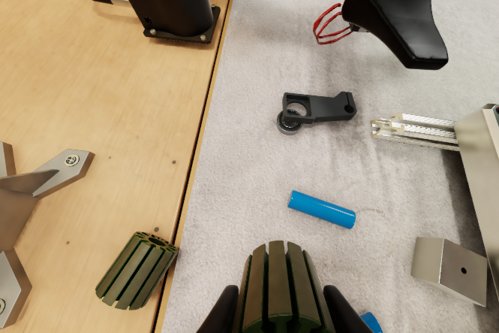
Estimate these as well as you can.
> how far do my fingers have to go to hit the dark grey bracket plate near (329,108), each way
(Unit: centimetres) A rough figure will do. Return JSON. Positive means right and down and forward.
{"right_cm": 7, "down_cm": -11, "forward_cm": 15}
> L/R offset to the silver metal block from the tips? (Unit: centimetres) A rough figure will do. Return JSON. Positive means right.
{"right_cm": 14}
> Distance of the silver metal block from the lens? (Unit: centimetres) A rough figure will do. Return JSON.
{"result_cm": 16}
